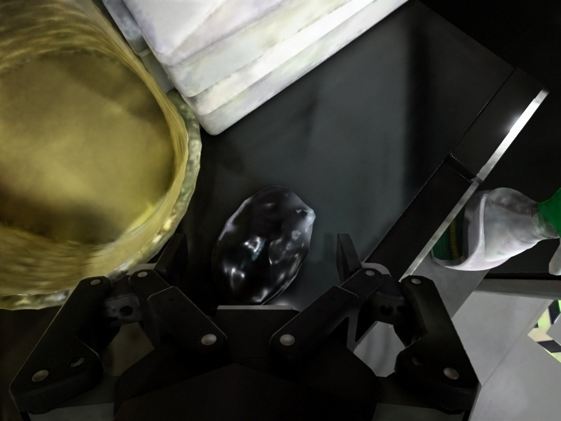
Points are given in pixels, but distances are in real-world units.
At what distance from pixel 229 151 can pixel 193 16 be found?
118 mm

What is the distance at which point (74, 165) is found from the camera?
0.253 m

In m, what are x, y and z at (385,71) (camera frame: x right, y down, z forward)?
(0.082, -0.109, 0.274)

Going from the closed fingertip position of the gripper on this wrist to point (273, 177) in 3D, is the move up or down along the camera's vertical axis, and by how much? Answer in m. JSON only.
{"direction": "up", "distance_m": 0.041}

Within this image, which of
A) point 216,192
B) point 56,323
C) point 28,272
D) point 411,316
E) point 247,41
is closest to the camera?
point 56,323

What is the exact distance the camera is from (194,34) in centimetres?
15.2

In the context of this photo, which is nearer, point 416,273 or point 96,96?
point 96,96

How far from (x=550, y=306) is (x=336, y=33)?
1608 mm

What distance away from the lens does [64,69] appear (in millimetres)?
267

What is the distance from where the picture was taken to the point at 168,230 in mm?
184

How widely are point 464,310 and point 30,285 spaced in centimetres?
150.3

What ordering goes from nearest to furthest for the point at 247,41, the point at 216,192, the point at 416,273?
the point at 247,41
the point at 216,192
the point at 416,273

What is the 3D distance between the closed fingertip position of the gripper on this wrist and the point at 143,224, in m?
0.090

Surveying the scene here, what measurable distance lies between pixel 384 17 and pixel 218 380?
299 millimetres

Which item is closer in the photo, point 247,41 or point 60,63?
point 247,41

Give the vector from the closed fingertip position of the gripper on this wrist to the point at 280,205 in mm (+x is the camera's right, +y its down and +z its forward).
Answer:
(10, -20, 32)

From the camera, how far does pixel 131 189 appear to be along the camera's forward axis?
0.823 feet

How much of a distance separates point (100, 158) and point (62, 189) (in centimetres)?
3.4

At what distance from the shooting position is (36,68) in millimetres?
267

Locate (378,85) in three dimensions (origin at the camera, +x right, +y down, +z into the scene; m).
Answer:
(0.076, -0.097, 0.272)

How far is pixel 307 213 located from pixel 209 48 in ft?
0.405

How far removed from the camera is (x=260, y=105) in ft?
0.878

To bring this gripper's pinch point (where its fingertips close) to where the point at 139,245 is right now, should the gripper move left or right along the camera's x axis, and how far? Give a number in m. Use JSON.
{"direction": "left", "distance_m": 0.073}

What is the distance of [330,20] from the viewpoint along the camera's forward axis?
22.5 cm

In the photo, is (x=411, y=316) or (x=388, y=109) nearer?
(x=411, y=316)

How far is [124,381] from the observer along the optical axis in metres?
0.107

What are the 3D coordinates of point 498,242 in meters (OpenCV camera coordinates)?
(0.253, 0.037, 0.404)
